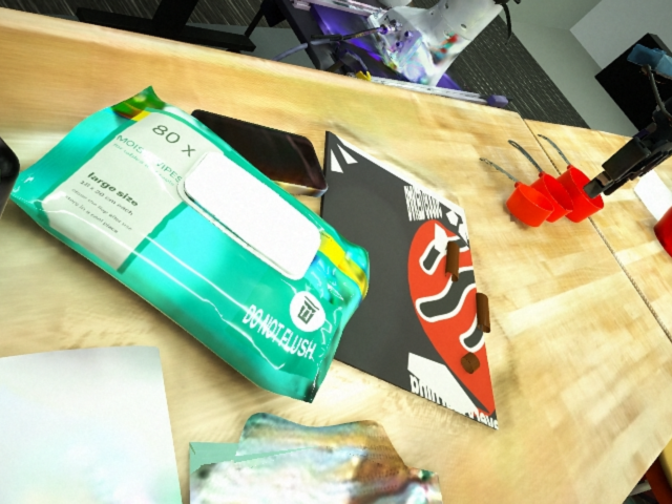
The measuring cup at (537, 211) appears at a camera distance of 79.6 centimeters.
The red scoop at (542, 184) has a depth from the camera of 87.8 centimeters.
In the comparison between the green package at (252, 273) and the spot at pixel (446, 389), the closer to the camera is the green package at (252, 273).
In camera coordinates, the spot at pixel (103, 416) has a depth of 33.2 centimeters.
